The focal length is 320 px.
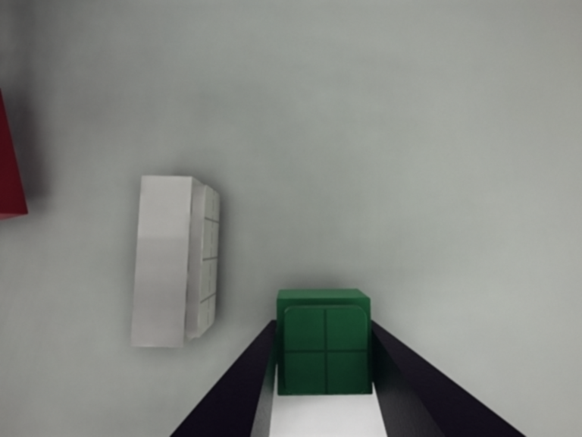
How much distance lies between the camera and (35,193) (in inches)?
6.07

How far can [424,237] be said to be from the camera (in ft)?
0.503

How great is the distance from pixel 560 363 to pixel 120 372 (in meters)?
0.202

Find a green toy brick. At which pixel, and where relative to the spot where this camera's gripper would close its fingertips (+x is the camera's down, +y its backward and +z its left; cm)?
(311, 365), offset (0.6, 1.7, 0.5)

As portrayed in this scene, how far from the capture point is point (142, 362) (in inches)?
5.82

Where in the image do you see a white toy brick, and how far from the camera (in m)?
(189, 248), 0.122 m

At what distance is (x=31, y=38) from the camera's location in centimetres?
16.1

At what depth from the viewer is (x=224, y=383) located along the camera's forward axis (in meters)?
0.079

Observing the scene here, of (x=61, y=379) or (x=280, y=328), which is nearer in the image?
(x=280, y=328)

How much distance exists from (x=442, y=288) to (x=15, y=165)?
0.194 metres

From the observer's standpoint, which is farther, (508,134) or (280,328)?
(508,134)

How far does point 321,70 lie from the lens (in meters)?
0.160

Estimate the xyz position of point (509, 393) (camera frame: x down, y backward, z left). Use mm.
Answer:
(80, -147, -100)

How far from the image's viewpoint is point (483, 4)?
0.163m

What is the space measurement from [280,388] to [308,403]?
0.168 feet

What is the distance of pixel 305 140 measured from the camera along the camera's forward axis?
15.7 cm

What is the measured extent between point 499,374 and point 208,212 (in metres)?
0.149

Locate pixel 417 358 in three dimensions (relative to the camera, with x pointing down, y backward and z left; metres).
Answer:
(0.039, -0.090, -0.035)

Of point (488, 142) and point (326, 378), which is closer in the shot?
point (326, 378)
